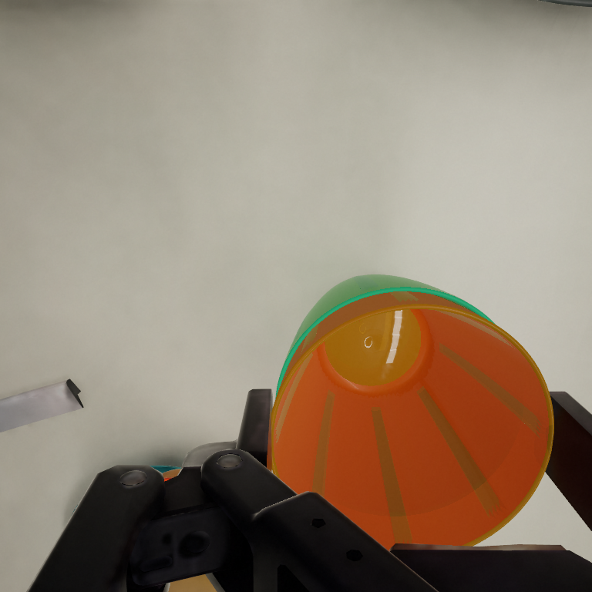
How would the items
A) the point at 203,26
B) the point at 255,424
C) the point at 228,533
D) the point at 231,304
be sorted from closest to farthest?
the point at 228,533 < the point at 255,424 < the point at 203,26 < the point at 231,304

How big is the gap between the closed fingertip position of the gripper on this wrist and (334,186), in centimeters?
10.7

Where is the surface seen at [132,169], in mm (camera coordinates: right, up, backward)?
(-70, 54, -237)

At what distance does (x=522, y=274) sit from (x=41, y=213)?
0.702 ft

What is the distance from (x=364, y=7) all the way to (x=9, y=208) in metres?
0.171

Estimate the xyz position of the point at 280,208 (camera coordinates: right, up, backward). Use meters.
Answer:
(-0.007, 0.038, -0.241)

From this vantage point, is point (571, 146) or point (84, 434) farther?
point (84, 434)

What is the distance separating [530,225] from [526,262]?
0.65 inches

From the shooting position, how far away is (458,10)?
220mm

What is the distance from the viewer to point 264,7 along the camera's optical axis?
0.723 ft

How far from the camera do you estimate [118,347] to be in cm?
25.7

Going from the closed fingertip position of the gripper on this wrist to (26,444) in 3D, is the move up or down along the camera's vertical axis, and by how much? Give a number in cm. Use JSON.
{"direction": "down", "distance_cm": 3.9}

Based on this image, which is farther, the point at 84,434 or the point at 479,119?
the point at 84,434

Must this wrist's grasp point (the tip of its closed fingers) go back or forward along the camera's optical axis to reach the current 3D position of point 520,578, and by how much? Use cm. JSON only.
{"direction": "back", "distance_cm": 8.2}

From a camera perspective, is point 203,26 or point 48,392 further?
point 48,392

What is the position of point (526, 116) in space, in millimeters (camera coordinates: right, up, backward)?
(96, 75, -230)

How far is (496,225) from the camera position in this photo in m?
0.242

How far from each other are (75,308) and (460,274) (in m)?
0.175

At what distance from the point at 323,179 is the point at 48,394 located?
0.527ft

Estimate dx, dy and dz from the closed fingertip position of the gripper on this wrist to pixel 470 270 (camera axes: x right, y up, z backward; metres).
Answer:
(0.047, 0.044, -0.078)

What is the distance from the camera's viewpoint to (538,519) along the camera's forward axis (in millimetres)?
280

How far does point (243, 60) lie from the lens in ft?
0.739

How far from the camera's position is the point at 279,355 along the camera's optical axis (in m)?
0.258

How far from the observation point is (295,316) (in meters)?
0.253

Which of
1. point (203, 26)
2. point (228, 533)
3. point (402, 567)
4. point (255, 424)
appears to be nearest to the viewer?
point (402, 567)

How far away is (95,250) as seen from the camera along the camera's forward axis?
0.806ft

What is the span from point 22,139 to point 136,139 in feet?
0.157
